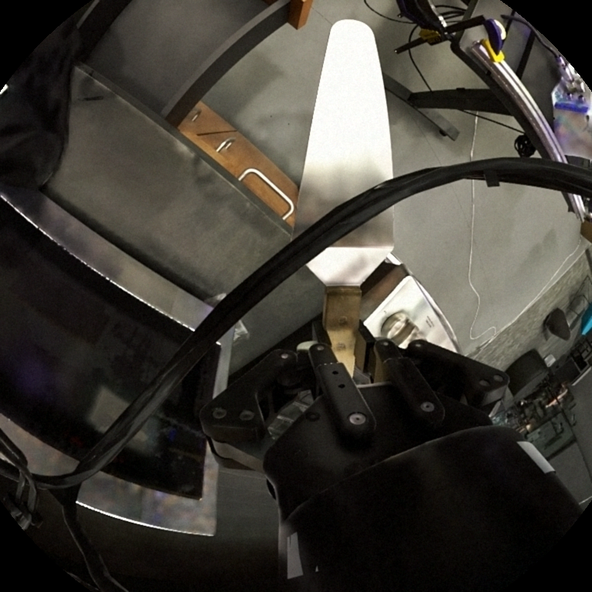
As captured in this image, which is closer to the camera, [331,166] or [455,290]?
[331,166]

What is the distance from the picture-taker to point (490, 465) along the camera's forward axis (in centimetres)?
2.6

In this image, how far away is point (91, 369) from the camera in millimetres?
167

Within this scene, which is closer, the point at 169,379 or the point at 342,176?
the point at 169,379

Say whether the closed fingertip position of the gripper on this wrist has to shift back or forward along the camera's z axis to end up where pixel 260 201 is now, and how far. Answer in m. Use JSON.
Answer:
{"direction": "forward", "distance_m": 0.135}

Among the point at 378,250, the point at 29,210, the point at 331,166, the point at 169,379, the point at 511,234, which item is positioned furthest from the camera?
the point at 511,234

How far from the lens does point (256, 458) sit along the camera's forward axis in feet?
0.224

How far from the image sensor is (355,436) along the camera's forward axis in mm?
63

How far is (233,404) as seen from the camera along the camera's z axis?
0.268 feet

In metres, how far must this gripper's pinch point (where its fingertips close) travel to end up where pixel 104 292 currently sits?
0.255

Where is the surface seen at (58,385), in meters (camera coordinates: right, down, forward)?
(-0.204, 0.076, 0.133)

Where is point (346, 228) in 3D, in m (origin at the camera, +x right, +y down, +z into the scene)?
(0.014, -0.019, 0.067)

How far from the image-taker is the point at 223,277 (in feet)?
1.139

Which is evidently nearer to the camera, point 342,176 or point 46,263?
point 342,176

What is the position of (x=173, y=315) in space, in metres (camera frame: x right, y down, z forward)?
(-0.153, 0.025, 0.284)

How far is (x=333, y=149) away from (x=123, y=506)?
0.279 m

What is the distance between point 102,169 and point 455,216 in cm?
156.4

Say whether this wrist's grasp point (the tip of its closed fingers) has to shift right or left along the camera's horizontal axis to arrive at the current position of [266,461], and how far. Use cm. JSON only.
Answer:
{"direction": "left", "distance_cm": 3.7}

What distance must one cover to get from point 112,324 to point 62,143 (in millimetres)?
259

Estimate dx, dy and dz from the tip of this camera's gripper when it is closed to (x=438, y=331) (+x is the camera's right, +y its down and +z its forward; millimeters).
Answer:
(227, 36, 218)

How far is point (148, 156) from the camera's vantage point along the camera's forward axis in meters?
0.228

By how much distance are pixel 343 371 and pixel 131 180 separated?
32.4 cm

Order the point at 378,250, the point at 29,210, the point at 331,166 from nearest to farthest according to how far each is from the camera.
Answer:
the point at 331,166
the point at 378,250
the point at 29,210

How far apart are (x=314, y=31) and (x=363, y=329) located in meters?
1.220

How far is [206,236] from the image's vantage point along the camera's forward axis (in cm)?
30.5

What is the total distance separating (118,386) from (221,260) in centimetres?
21.0

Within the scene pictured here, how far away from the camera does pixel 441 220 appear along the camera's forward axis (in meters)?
1.209
